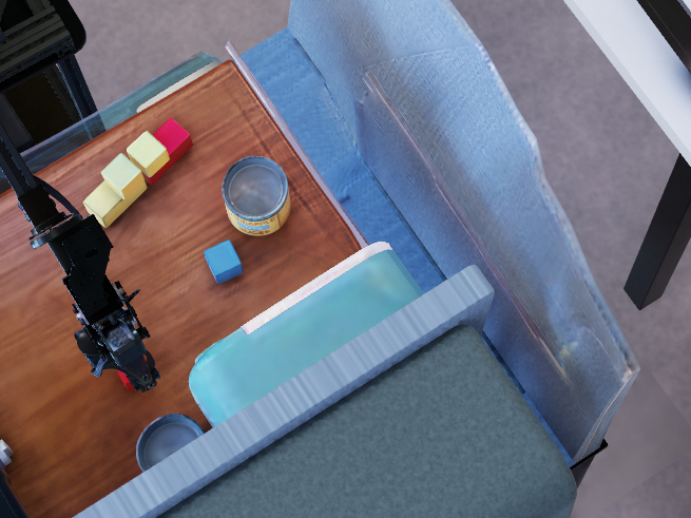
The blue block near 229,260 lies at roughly 1.75 metres from the camera.
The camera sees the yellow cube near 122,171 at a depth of 1.75 metres.
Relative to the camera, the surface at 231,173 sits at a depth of 1.75 metres.
